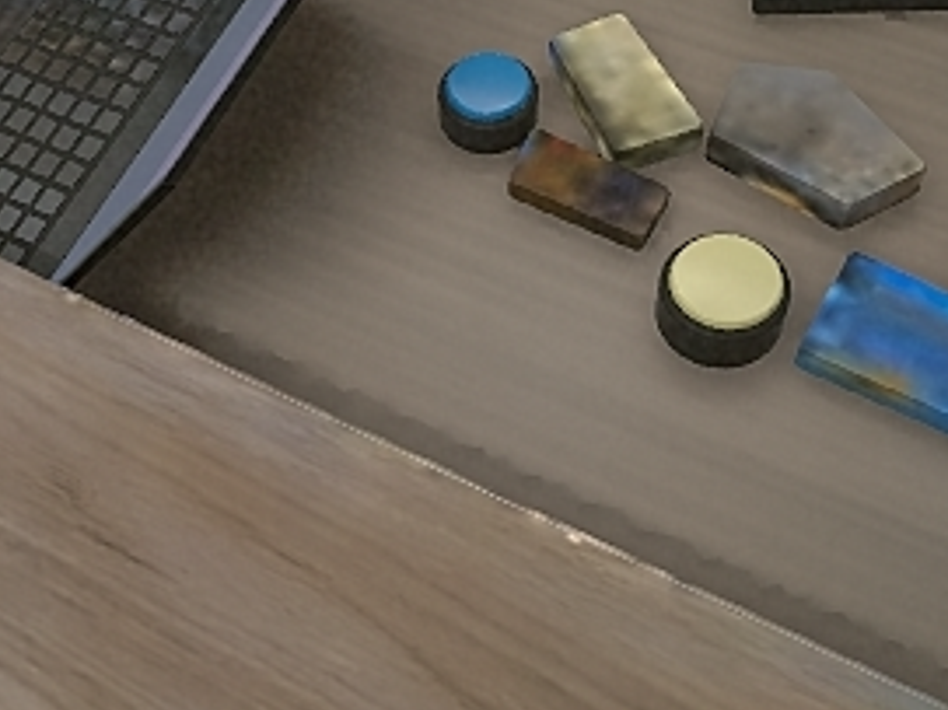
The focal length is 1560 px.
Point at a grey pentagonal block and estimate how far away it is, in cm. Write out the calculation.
Pixel: (802, 148)
Endpoints: (726, 94), (915, 195)
Size in the image = sqrt((915 - 726)**2 + (195 - 94)**2) = 214 px
Real size ~ 11.4 cm
Depth = focal length * real size / size in the image = 1560 * 11.4 / 214 = 83.1 cm
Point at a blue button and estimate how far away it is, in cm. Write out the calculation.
Pixel: (491, 85)
Endpoints: (437, 103), (538, 103)
Size in the image = 538 - 437 = 101 px
Real size ~ 5.7 cm
Depth = focal length * real size / size in the image = 1560 * 5.7 / 101 = 88.0 cm
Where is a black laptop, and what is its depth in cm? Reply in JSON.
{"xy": [15, 36], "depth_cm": 97.2}
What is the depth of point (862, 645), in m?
0.723
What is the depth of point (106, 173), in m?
0.905
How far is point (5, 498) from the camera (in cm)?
63.5
